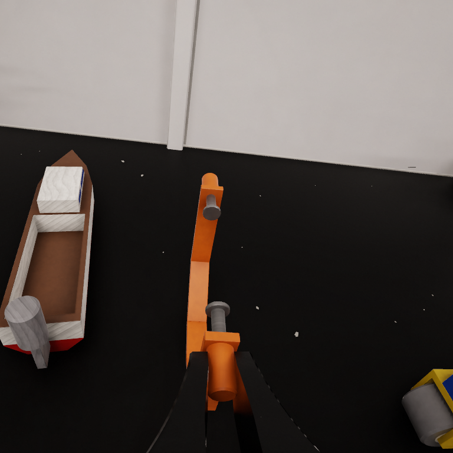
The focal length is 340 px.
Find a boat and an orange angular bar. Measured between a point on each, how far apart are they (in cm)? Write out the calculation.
Boat: pixel (31, 306), depth ≈ 18.7 cm
Orange angular bar: pixel (217, 356), depth ≈ 12.8 cm
Gap across the image ≈ 10.0 cm
Depth gap = 18.7 - 12.8 = 5.9 cm
Distance = sqrt(gap across the image^2 + depth gap^2) = sqrt(10.0^2 + 5.9^2) = 11.6 cm
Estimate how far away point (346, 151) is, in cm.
50.4
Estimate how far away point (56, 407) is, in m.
0.22
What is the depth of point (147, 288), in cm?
29.6
